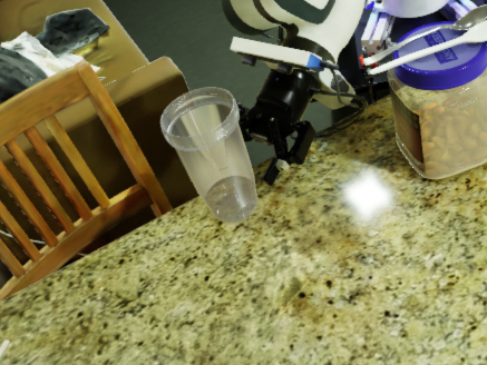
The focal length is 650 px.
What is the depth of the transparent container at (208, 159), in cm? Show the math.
Actual size ≈ 19.4 cm
Opposite edges: (186, 92), (248, 215)
Size in pixels = √((248 - 186)² + (215 - 92)²) = 138 px
Distance from the camera = focal length × actual size / size in pixels = 650 × 19.4 / 138 = 91.4 cm
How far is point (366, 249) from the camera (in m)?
0.835
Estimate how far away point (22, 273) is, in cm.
135.1
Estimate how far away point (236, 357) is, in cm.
77.8
